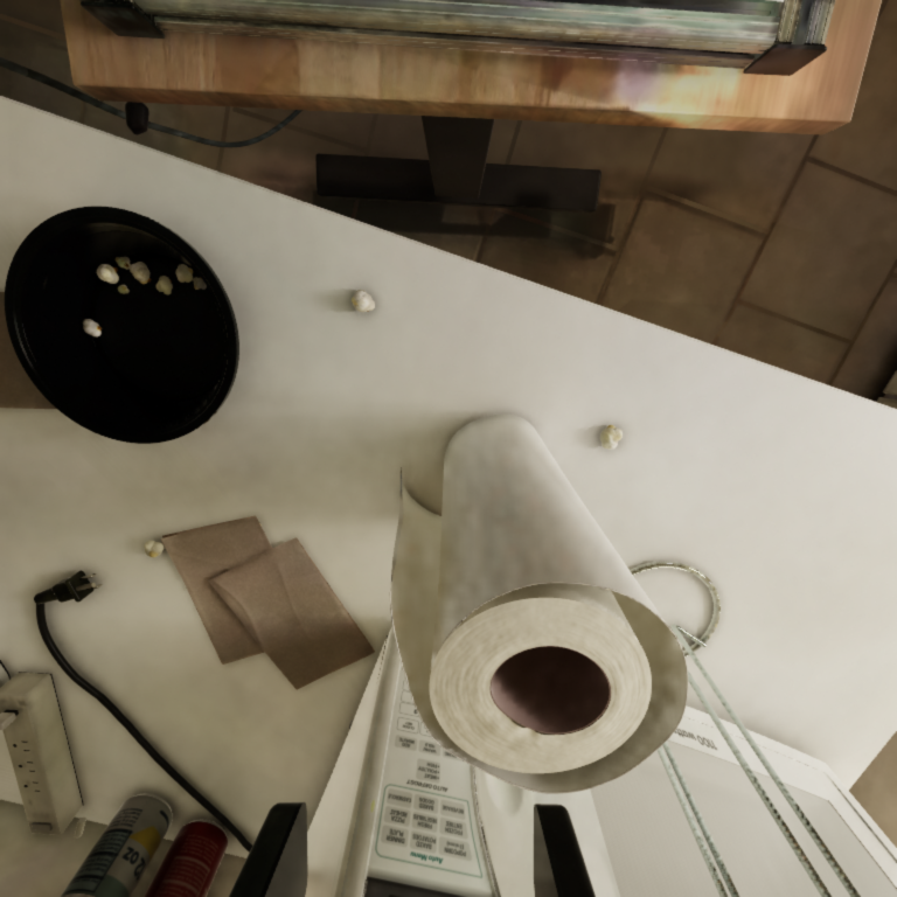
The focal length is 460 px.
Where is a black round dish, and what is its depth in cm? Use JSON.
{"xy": [130, 371], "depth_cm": 42.0}
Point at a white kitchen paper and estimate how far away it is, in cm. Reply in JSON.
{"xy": [553, 624], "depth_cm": 16.6}
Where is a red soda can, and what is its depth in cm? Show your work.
Pixel: (187, 864)
Opposite edges: (167, 853), (214, 877)
Apparent span = √((214 - 167)² + (877 - 853)²) = 53 px
Real span ≈ 6.5 cm
Depth = focal length · real span / apparent span = 460 · 6.5 / 53 = 56.4 cm
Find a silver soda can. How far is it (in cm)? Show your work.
Pixel: (127, 827)
Opposite edges: (98, 838), (145, 870)
Apparent span = √((145 - 98)² + (870 - 838)²) = 57 px
Real span ≈ 6.6 cm
Depth = focal length · real span / apparent span = 460 · 6.6 / 57 = 53.3 cm
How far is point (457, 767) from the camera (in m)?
0.341
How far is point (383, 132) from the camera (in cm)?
101.5
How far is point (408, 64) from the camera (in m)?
0.353
